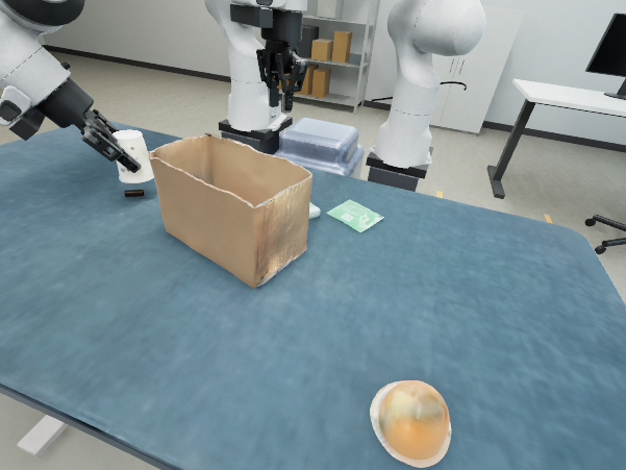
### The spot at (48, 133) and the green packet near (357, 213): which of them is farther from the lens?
spot at (48, 133)

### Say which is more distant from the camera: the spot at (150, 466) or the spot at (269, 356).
spot at (150, 466)

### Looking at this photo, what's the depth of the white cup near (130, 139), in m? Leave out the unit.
0.618

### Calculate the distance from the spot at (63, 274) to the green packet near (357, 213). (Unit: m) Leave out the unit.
0.532

